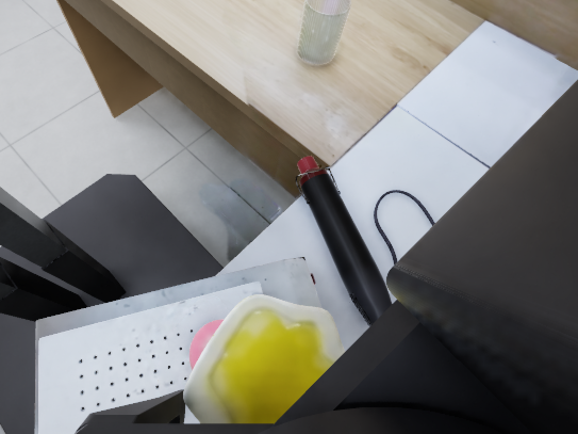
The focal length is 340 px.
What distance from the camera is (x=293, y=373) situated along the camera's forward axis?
18.8 centimetres

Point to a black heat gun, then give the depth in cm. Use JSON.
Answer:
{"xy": [326, 217], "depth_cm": 42.6}

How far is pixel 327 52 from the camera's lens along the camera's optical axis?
56.3 centimetres

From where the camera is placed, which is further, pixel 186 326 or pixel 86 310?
pixel 86 310

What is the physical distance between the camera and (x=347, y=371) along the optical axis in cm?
3.9

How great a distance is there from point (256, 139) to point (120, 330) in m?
0.435

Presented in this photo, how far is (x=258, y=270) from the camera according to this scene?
33.5 centimetres

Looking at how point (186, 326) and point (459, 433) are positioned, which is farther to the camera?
point (186, 326)

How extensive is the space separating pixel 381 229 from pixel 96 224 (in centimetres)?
81.9

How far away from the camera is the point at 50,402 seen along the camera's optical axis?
0.217 metres

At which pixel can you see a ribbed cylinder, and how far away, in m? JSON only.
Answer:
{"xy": [327, 6], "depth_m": 0.552}

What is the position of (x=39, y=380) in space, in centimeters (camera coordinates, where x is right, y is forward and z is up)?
(-17.1, 22.1, -11.2)

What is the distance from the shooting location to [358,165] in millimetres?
509

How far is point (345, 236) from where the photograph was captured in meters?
0.413

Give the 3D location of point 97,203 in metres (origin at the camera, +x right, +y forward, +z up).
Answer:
(-0.571, 0.954, 0.041)

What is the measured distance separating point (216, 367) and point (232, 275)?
0.484ft

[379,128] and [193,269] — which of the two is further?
[193,269]

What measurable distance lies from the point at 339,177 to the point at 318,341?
0.330 meters

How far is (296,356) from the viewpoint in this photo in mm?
192
